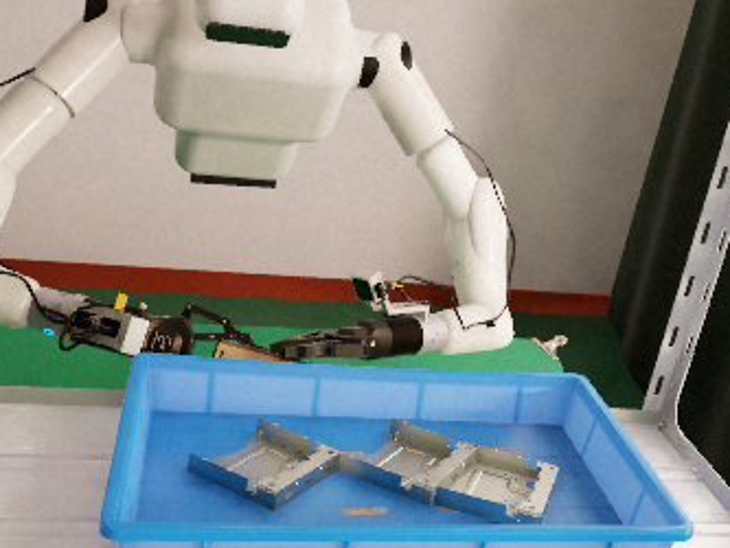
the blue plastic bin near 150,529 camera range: 0.92 meters.
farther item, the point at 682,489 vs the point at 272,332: The point at 272,332.
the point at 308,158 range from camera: 3.23 meters.
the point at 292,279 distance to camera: 3.43 meters.
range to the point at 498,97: 3.19 meters.
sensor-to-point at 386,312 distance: 1.59 meters.
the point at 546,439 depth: 1.29 meters.
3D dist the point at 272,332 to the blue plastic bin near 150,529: 1.03 meters.
